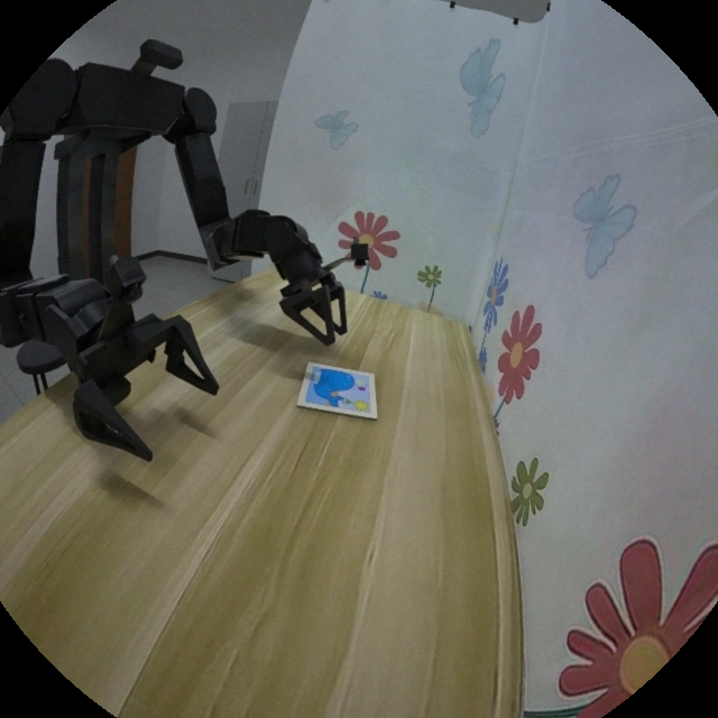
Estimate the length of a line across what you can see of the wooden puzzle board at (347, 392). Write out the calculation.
Actual size ≈ 10.9 cm
Opposite edges: (301, 384), (375, 398)
Size in the image = √((375 - 301)² + (398 - 384)²) = 75 px
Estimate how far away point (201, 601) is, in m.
0.155
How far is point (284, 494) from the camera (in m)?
0.270
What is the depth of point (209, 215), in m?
0.592
